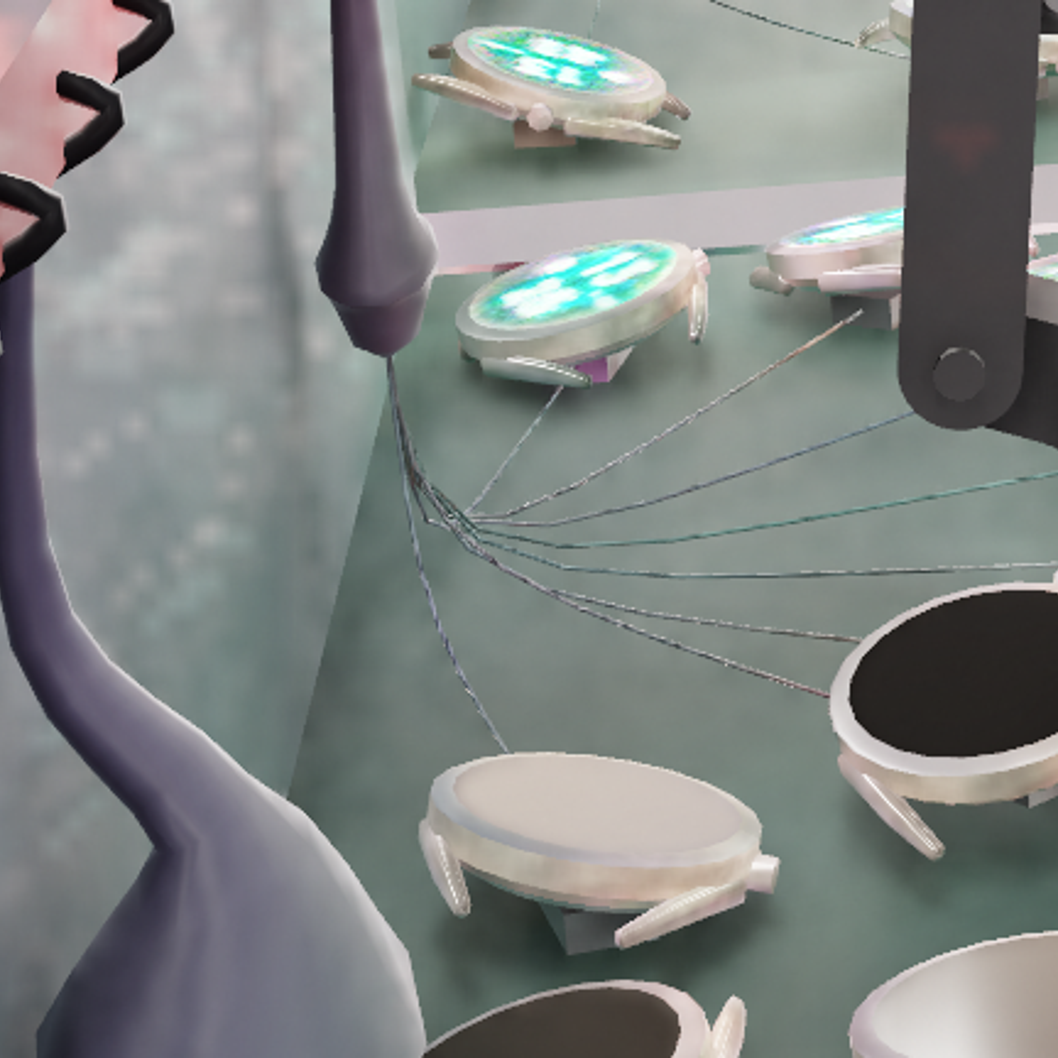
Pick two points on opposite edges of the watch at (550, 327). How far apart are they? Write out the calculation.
Actual size ≈ 4.8 cm
Opposite edges: (460, 357), (705, 276)
Apparent size = sqrt((705 - 460)^2 + (357 - 276)^2) = 258 px
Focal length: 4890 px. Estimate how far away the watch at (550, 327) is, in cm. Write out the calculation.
Depth = focal length * actual size / apparent size = 4890 * 4.8 / 258 = 91.0 cm
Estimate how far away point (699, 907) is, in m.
0.66
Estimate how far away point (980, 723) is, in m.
0.68
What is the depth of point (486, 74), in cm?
102.0
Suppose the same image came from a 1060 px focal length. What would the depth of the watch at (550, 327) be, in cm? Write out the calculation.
Depth = focal length * actual size / apparent size = 1060 * 4.8 / 258 = 19.7 cm
